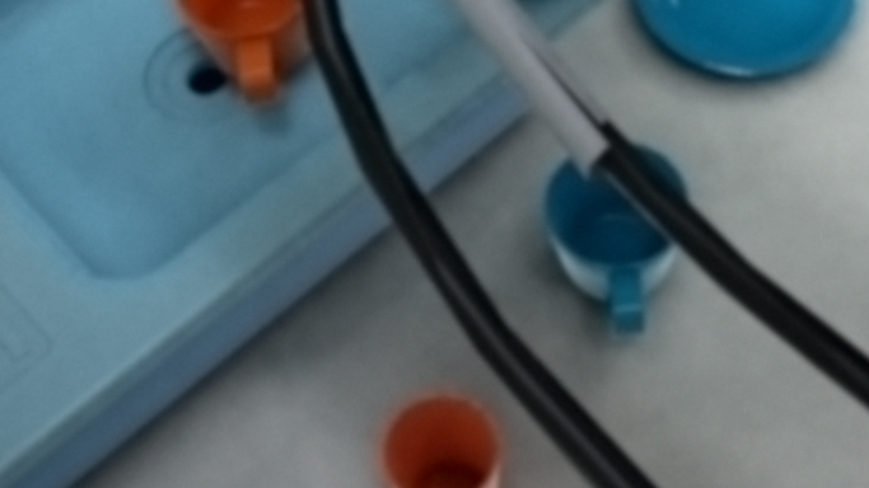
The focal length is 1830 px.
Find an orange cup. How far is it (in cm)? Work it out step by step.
Pixel: (457, 436)
Opposite edges: (383, 470), (497, 470)
Size in pixels = 497 − 383 = 114 px
Real size ≈ 3.9 cm
Distance from the camera = focal length × real size ÷ size in pixels = 1830 × 3.9 ÷ 114 = 62.6 cm
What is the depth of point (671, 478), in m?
0.68
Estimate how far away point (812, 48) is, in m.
0.77
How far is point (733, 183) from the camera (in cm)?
75.0
